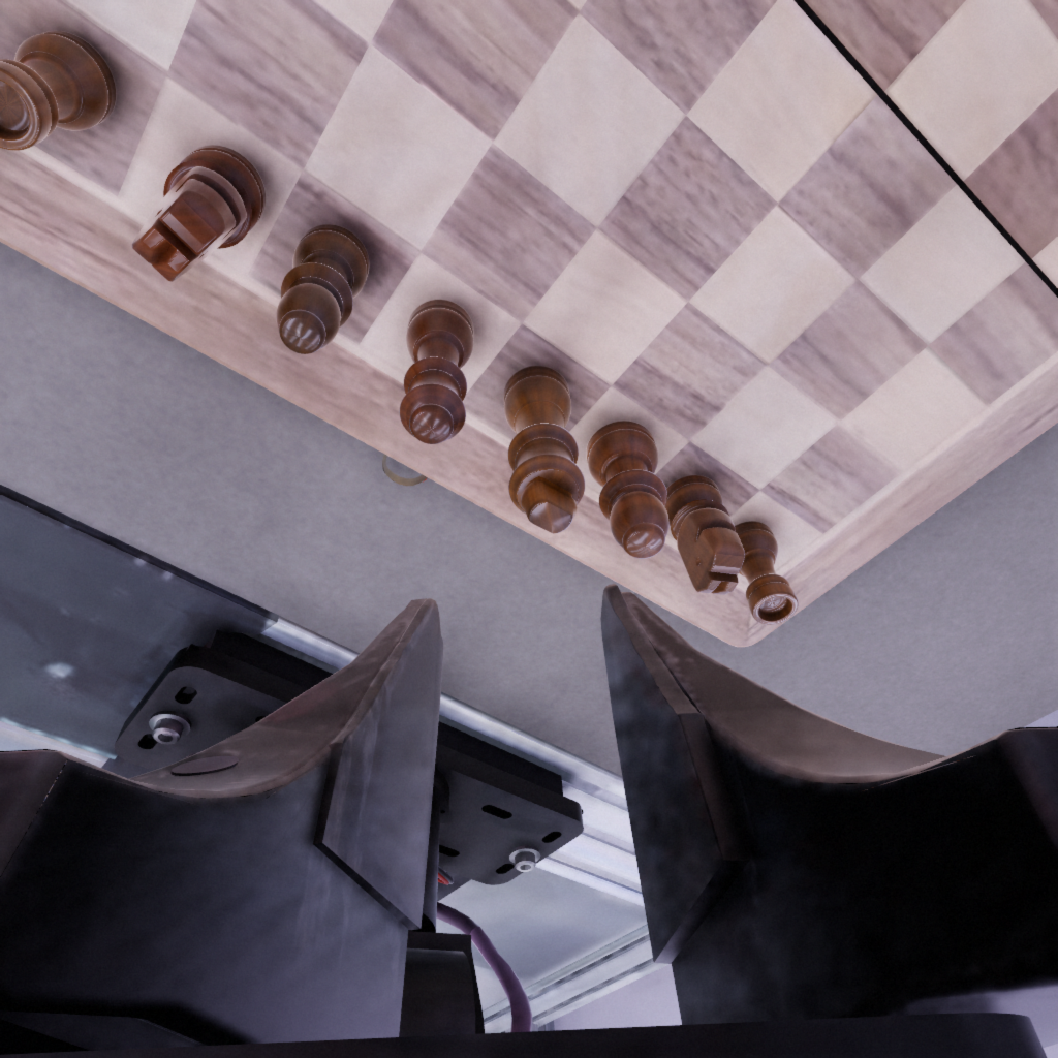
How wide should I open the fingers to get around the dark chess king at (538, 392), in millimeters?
17 millimeters

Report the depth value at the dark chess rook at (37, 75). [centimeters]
13.4 centimeters

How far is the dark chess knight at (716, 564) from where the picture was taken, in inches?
7.9 inches

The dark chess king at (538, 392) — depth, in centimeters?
19.3 centimeters

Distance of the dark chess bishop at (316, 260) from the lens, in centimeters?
16.8 centimeters

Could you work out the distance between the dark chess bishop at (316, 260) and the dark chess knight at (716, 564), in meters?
0.124 meters

